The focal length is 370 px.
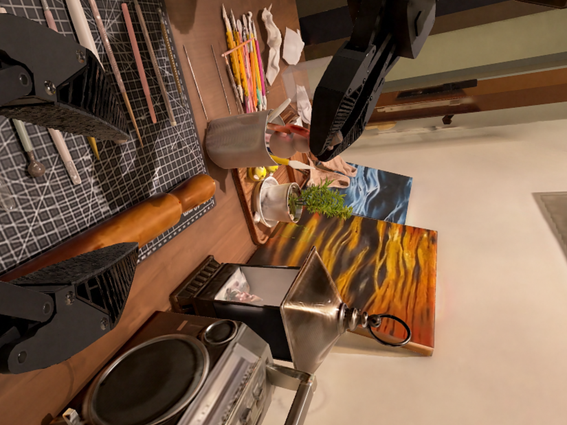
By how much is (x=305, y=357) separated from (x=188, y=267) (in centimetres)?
19.3

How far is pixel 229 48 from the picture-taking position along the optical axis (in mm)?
592

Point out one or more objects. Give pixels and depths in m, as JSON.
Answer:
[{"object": "potted plant", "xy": [283, 203], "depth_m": 0.633}, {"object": "bronze lantern", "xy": [291, 317], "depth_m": 0.388}]

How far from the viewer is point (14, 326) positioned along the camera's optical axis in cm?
10.6

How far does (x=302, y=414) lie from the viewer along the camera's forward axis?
327 millimetres

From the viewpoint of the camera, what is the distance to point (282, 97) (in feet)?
2.605

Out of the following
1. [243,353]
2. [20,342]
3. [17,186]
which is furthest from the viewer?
[243,353]

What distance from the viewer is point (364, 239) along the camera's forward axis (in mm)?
701

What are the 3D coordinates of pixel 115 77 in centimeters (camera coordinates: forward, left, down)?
(38.1, 17.8, -14.3)

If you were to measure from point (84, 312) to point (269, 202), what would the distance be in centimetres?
52.4

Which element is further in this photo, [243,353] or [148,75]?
[148,75]

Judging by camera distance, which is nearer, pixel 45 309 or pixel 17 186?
pixel 45 309

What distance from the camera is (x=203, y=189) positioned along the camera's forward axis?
46.0 centimetres

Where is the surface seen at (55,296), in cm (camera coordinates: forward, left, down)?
(11.3, 7.2, 2.6)

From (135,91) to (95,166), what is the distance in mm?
105

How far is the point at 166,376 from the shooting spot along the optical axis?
0.335m

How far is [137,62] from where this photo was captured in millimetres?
406

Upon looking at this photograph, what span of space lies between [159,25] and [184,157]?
16.2cm
